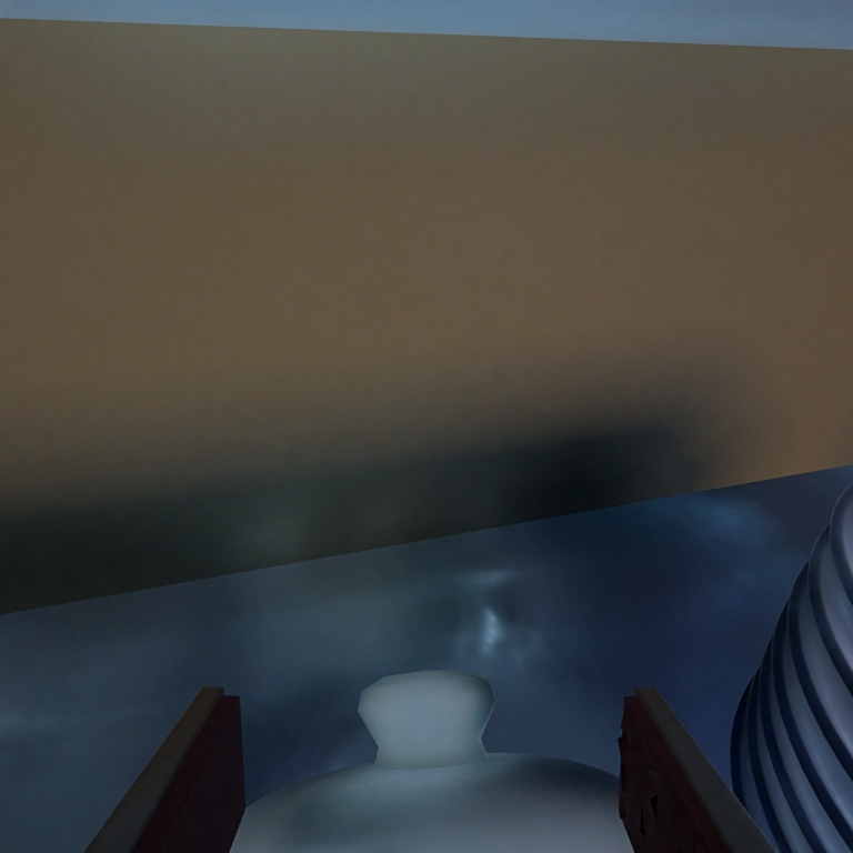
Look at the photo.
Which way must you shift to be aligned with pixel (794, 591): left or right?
The answer is right.
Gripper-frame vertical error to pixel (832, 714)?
It's 2.1 cm down in the gripper's frame.
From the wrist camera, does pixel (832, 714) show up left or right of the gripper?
That's right.
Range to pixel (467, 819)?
Close to 11.5 cm.
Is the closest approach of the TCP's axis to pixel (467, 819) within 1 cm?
No.
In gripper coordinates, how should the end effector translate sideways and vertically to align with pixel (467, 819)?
It's 0.7 cm right and 2.2 cm down in the gripper's frame.
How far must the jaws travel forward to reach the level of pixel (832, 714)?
That'd be 4.1 cm.
